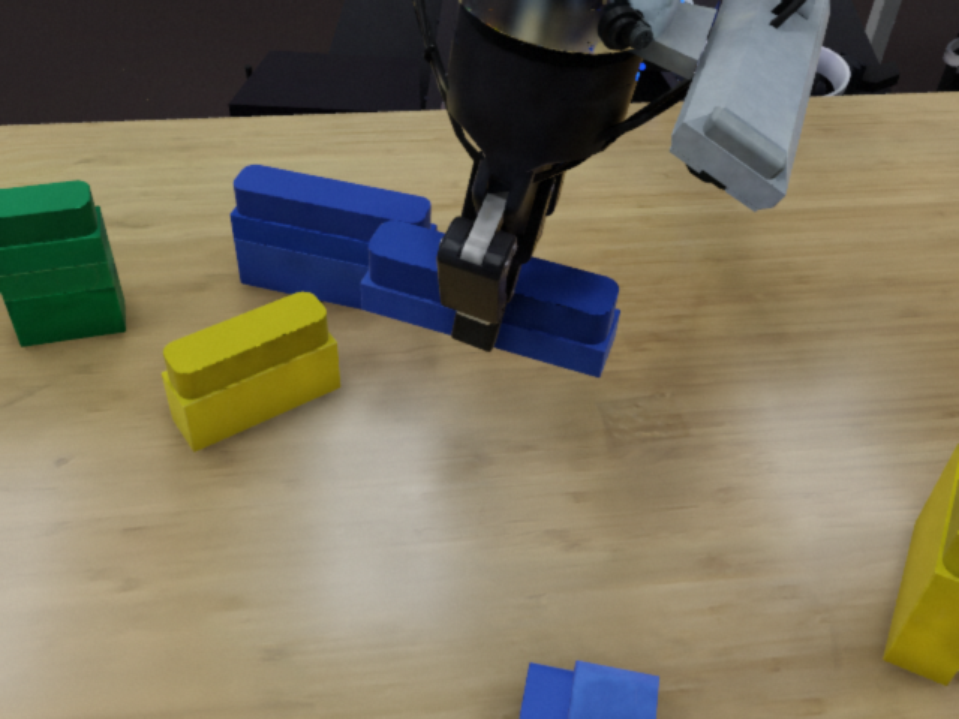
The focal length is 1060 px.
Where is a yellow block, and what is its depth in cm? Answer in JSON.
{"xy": [250, 351], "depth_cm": 57.5}
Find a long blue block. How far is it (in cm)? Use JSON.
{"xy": [553, 313], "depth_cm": 49.7}
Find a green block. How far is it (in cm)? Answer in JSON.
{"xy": [50, 211], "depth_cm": 59.2}
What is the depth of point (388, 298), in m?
0.526
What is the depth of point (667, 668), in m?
0.511
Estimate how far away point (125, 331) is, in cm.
66.2
